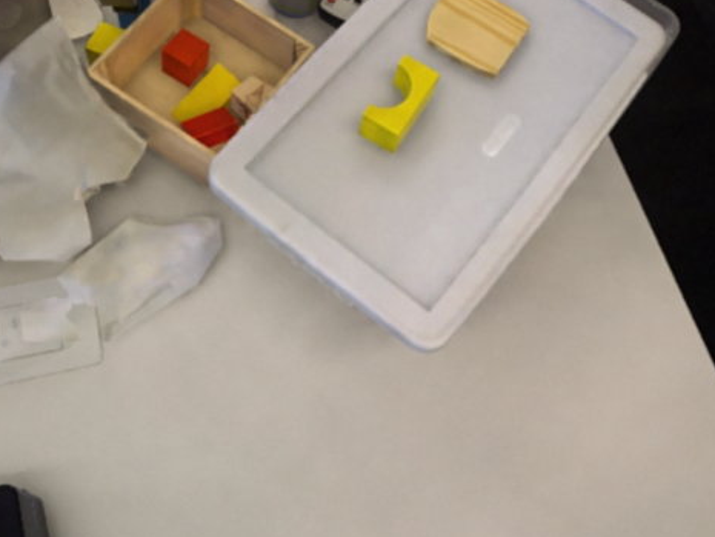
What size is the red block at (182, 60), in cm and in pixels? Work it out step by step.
Actual size ≈ 4.1 cm
Opposite edges: (172, 77), (197, 37)
Apparent size = √((197 − 172)² + (77 − 37)²) = 47 px
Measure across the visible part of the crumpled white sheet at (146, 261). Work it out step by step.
Actual size ≈ 16.6 cm
Opposite edges: (25, 341), (213, 218)
Apparent size = √((213 − 25)² + (341 − 218)²) = 225 px
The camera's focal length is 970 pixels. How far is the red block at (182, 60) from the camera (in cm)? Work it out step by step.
Depth = focal length × actual size ÷ apparent size = 970 × 4.1 ÷ 47 = 84.6 cm
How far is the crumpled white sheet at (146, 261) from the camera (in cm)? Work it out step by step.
Depth = focal length × actual size ÷ apparent size = 970 × 16.6 ÷ 225 = 71.6 cm
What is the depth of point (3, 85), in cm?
70.8
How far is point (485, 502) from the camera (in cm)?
70.3
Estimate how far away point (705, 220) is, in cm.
168.2
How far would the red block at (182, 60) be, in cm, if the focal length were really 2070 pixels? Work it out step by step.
Depth = focal length × actual size ÷ apparent size = 2070 × 4.1 ÷ 47 = 180.6 cm
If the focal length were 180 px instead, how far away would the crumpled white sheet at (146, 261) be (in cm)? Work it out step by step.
Depth = focal length × actual size ÷ apparent size = 180 × 16.6 ÷ 225 = 13.3 cm
